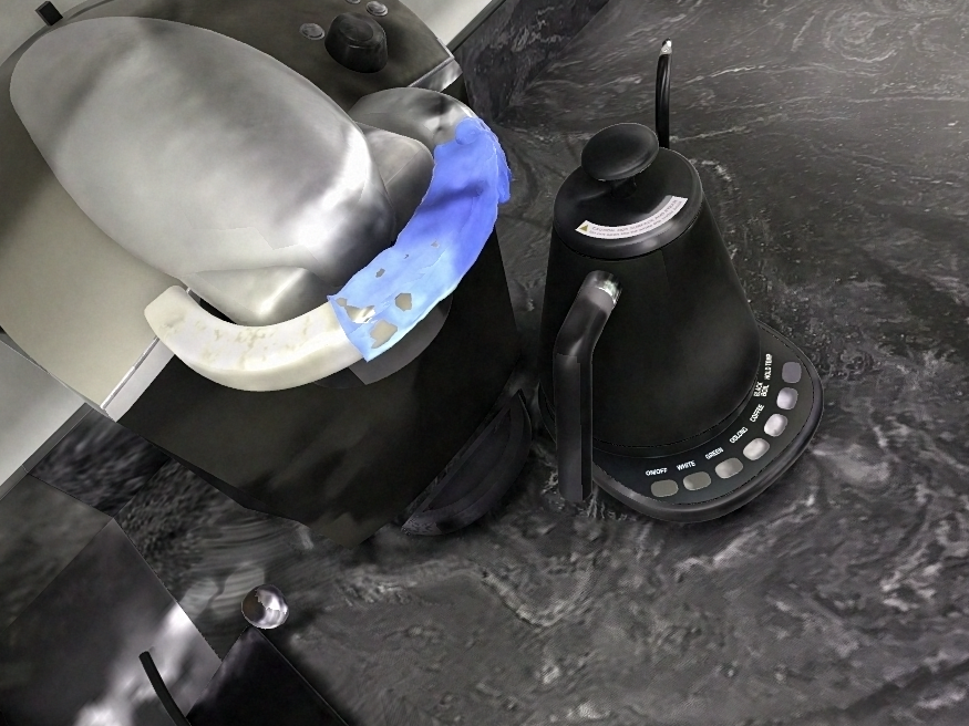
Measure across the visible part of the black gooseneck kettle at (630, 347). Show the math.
Physical size: about 13.5 cm
Edge pixels: (537, 366), (756, 322)
Size in the image = sqrt((756 - 537)^2 + (366 - 322)^2) = 223 px
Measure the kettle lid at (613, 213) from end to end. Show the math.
Physical size: about 7.3 cm
Edge pixels: (581, 253), (666, 148)
Size in the image = sqrt((666 - 581)^2 + (253 - 148)^2) = 135 px
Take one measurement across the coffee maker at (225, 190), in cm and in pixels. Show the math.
Physical size: about 36.2 cm
Edge pixels: (14, 50), (509, 378)
Size in the image = sqrt((509 - 14)^2 + (378 - 50)^2) = 594 px
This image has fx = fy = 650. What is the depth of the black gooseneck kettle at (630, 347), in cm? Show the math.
Distance = focal length * physical size / size in the image = 650 * 13.5 / 223 = 39.3 cm
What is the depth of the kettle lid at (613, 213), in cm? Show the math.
Distance = focal length * physical size / size in the image = 650 * 7.3 / 135 = 35.1 cm
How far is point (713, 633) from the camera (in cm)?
39.7
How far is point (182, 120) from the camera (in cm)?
24.6
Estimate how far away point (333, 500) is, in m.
0.45
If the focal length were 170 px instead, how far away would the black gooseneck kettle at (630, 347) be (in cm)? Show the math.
Distance = focal length * physical size / size in the image = 170 * 13.5 / 223 = 10.3 cm
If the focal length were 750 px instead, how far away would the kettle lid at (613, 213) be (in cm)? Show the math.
Distance = focal length * physical size / size in the image = 750 * 7.3 / 135 = 40.6 cm
